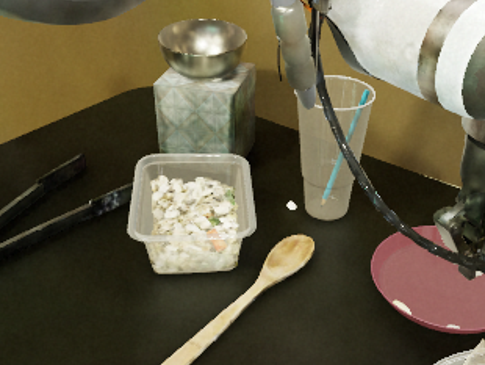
(1) width check, the clear plastic box at pixel (x=161, y=249) vs 300 mm: is it wider
Solution: no
(2) Which lies at a shorter distance from the camera: the wooden spoon at pixel (x=279, y=263) or the silver metal bowl at pixel (x=210, y=49)?
Solution: The wooden spoon is in front.
(3) Could you tell me how far apart the clear plastic box at pixel (x=161, y=249) and the wooden spoon at pixel (x=279, y=263) really are?
Solution: About 136 mm apart.
